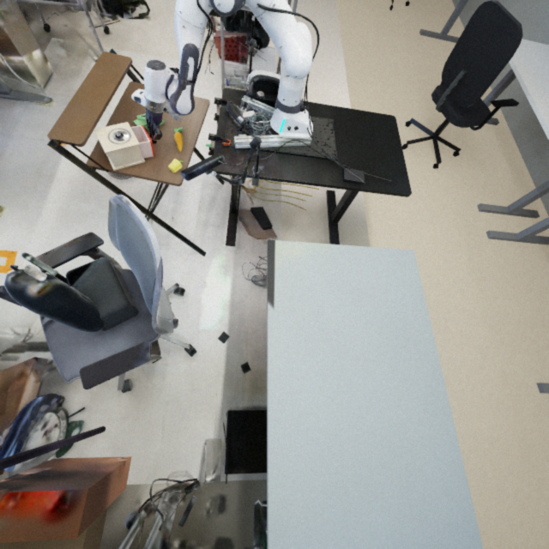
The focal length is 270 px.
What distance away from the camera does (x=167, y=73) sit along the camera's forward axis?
3.577 feet

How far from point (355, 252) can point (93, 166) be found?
1323 millimetres

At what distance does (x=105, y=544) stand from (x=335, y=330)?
5.027ft

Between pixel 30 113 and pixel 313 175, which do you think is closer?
pixel 313 175

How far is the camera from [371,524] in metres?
0.91

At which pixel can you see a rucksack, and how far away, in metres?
(113, 304), 1.142 metres

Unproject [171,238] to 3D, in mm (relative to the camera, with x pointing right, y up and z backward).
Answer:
(-755, 260, -1977)

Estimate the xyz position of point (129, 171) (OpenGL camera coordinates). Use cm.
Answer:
(-69.9, 49.6, -130.9)

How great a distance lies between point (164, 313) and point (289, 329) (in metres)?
0.57

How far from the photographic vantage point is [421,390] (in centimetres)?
110.7

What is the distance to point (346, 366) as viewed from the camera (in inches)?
43.11

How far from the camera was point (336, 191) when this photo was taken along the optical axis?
2.41 meters

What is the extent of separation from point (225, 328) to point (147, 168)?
1038 mm

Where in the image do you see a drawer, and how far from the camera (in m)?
(145, 144), 1.281 m

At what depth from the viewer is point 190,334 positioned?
68.82 inches

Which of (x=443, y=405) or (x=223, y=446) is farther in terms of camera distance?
(x=223, y=446)

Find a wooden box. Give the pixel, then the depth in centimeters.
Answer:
(120, 151), 123.3 centimeters

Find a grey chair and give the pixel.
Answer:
(136, 244)

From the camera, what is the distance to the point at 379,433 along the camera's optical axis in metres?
1.02

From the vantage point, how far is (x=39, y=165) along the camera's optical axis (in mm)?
2029

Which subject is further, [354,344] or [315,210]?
[315,210]
